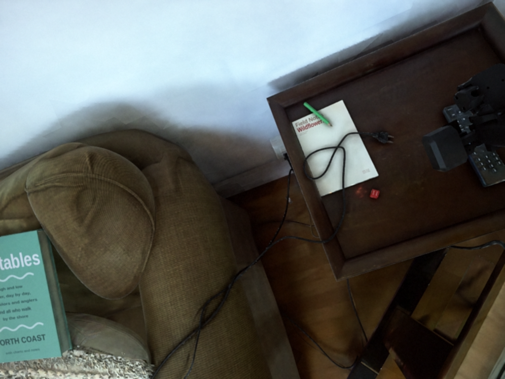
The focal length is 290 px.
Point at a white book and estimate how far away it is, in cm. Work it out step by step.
Location: (306, 132)
Endpoints: (298, 141), (351, 117)
Apparent span = √((351 - 298)² + (141 - 117)²) = 58 px
Physical span ≈ 12.3 cm
Depth = focal length · physical span / apparent span = 290 · 12.3 / 58 = 61.5 cm
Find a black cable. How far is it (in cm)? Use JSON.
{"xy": [379, 135], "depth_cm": 59.3}
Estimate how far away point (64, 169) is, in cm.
50.0
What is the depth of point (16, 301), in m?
0.527
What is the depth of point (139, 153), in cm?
62.7
